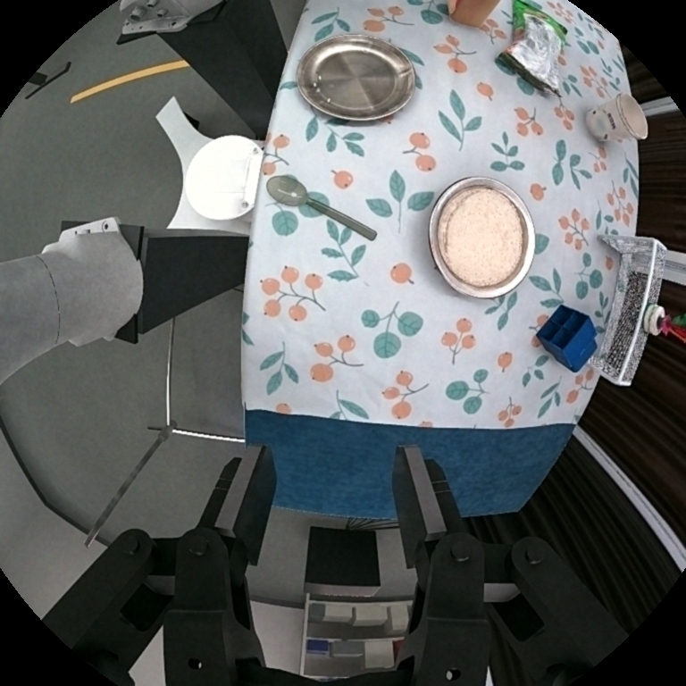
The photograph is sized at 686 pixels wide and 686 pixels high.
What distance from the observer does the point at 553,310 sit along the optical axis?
1.066 feet

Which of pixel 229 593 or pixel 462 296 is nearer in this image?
pixel 229 593

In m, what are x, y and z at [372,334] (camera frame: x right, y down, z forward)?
(0.035, -0.010, 0.339)

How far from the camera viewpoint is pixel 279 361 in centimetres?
35.2

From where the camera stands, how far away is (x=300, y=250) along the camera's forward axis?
0.30 metres

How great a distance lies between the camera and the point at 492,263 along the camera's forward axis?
0.28 metres

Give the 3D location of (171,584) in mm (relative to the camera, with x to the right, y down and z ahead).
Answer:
(-43, 61, 43)

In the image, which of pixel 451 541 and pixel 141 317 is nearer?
pixel 451 541

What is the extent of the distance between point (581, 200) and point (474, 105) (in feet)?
0.67

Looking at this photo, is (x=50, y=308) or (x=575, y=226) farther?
(x=575, y=226)

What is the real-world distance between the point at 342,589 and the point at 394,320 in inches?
66.14

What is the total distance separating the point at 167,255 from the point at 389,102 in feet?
1.21

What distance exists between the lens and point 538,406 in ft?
1.24

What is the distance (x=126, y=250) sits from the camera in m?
0.28

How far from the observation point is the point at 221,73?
0.35 meters

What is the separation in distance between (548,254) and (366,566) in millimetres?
1756

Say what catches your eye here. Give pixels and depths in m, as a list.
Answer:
- white mesh rack (618, 380): 0.233 m
- silver metal plate (344, 74): 0.225 m
- metal bowl (514, 276): 0.276 m
- blue compartmented box (577, 327): 0.299 m

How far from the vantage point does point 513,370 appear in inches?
14.01
